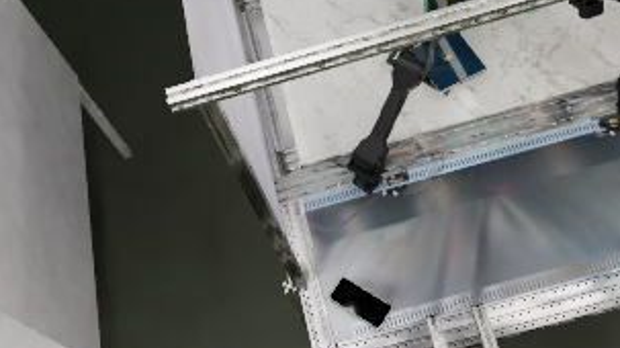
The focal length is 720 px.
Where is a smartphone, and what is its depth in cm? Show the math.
Location: (352, 295)
Edges: (334, 286), (386, 319)
Apparent span = sqrt((386 - 334)^2 + (319 - 286)^2) = 62 px
Actual span: about 15.4 cm
Distance from the camera = focal length * actual span / apparent span = 720 * 15.4 / 62 = 178.8 cm
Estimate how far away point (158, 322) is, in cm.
270.0
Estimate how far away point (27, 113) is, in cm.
207.7
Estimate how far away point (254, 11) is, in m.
2.447
